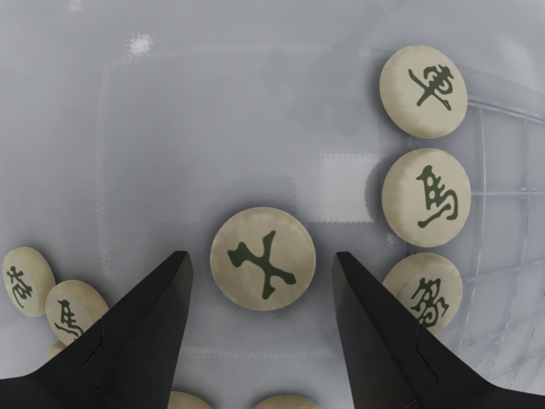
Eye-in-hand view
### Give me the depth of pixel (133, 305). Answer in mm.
Depth: 53 mm.

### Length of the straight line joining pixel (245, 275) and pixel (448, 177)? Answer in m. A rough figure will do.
Somewhere around 0.08 m.

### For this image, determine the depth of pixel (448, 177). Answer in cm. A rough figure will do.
Looks like 8 cm.

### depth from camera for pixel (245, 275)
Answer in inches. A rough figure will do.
It's roughly 3 in from the lens.

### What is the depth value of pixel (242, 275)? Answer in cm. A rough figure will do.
Close to 9 cm.

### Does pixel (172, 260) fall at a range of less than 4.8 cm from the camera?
No

